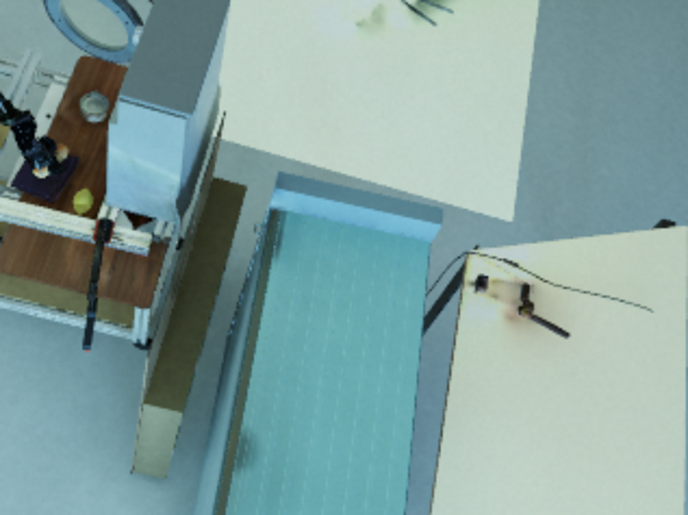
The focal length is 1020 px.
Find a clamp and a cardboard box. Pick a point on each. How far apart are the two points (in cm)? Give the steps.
Clamp: pixel (105, 231), depth ≈ 225.2 cm
Cardboard box: pixel (194, 320), depth ≈ 242.6 cm
Offset across the image ≈ 26.3 cm
Depth offset = 242.6 − 225.2 = 17.4 cm
Total distance = √(offset across the image² + depth offset²) = √(26.3² + 17.4²) = 31.5 cm
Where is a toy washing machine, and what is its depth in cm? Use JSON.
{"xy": [153, 155], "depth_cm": 207.9}
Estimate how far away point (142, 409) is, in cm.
235.0
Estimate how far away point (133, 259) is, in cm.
229.3
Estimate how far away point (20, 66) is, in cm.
239.5
